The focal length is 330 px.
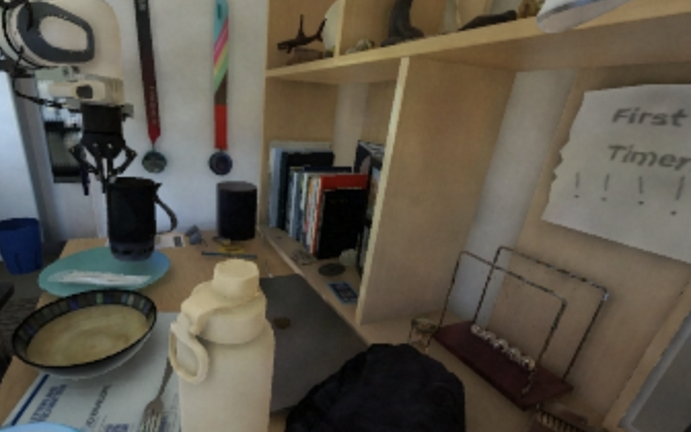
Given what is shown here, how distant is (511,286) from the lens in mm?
654

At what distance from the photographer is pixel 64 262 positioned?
2.167 ft

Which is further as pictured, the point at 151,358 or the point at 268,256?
the point at 268,256

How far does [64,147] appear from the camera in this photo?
1956 millimetres

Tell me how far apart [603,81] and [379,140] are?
1.525 ft

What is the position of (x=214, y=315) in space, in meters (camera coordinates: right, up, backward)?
(-0.108, -0.081, -0.243)

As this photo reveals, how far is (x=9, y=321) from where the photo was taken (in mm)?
1369

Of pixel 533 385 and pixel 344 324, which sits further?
pixel 344 324

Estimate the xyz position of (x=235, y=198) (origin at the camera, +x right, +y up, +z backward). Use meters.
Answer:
(-0.338, 0.046, -0.927)

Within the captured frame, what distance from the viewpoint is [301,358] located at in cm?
51.7

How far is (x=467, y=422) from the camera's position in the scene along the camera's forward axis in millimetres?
470

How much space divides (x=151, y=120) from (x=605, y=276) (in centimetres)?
110.7

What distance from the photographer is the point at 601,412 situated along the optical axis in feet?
1.807

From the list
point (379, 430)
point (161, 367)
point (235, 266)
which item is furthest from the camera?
point (161, 367)

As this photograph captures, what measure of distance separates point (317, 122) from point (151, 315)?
0.805 m

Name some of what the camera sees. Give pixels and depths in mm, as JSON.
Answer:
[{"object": "cream water bottle", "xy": [210, 420], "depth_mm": 258}, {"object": "medal", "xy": [221, 54], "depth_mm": 1018}, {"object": "bowl", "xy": [56, 340], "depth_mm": 431}, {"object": "swinging ball desk toy", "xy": [521, 373], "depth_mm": 574}, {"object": "black mug", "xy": [124, 223], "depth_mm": 626}]

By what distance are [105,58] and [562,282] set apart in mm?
865

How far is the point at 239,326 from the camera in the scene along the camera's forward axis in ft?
0.822
